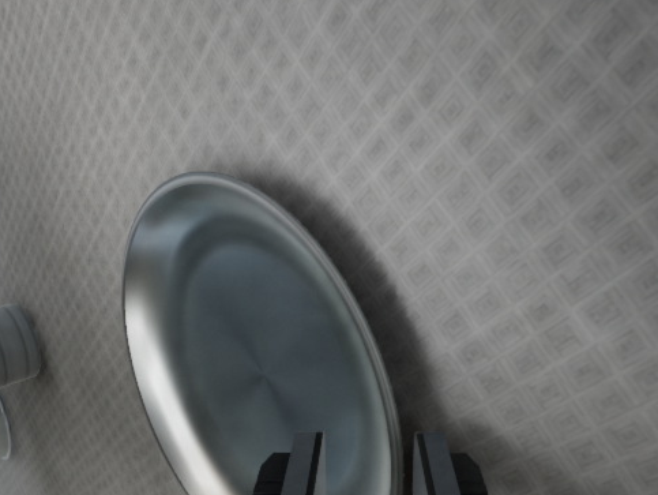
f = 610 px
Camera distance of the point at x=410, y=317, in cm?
Roughly 15.8 centimeters.
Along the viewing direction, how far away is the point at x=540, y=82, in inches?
It's about 4.8 inches away.
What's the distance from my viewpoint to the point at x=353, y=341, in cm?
About 16.9 centimeters.
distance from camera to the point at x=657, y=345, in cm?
Around 11.4 centimeters.
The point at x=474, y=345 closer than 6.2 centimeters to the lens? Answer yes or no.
No
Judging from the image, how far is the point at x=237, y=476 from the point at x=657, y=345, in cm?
~16.8 centimeters
